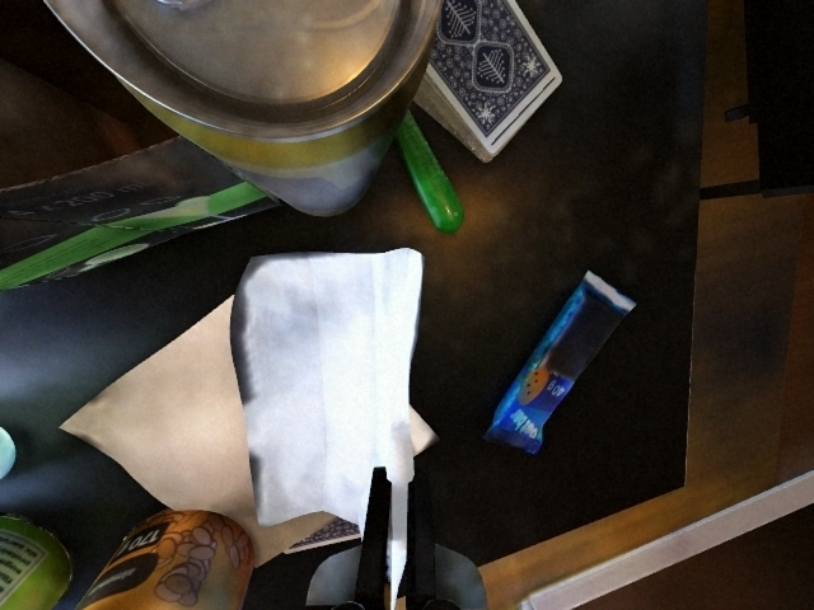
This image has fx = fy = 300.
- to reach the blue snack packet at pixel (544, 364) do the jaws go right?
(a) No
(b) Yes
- (b)
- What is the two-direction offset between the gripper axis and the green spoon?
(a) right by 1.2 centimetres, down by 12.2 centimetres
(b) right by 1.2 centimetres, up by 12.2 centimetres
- (b)
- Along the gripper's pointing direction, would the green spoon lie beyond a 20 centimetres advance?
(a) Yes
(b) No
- (b)
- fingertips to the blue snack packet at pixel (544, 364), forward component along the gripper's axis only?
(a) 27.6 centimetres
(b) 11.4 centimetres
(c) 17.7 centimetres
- (b)
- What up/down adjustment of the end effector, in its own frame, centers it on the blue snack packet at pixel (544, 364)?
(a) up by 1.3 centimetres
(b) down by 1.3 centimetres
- (b)
